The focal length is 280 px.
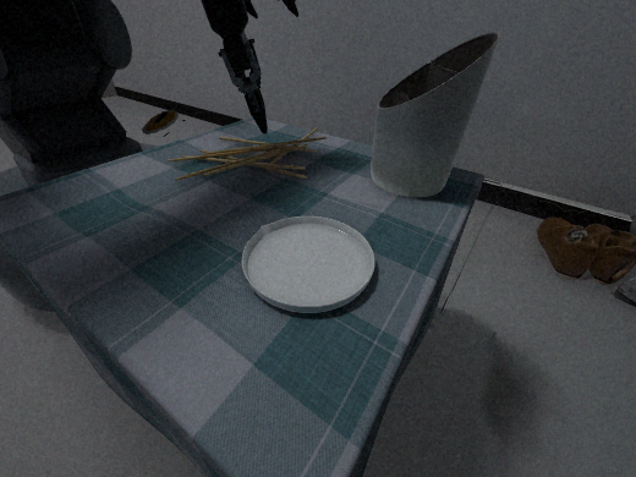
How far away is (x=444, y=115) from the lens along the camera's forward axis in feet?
1.013

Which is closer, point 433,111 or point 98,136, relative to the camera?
point 433,111

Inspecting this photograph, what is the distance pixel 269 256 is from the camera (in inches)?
10.78

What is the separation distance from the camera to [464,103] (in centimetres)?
30.6

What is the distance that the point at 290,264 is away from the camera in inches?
10.47

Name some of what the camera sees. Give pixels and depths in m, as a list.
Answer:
- round white dish [344, 258]: 0.275 m
- tan shoe [571, 240]: 0.844 m
- white container [422, 137]: 0.325 m

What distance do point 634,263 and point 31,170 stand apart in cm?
154.1

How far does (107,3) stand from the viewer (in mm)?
545

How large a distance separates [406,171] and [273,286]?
223 millimetres

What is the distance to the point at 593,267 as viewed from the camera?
0.862 metres

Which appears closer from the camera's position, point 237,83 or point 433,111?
point 433,111

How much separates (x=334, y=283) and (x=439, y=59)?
0.332 m

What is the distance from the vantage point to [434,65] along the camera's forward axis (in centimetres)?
35.5

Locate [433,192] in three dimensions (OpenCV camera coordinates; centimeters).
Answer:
(15.3, -6.1, 37.5)

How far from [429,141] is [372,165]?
0.295ft

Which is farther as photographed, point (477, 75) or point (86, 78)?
point (86, 78)

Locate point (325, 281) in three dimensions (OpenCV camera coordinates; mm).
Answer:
(7, 38, 251)

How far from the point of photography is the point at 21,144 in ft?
1.993
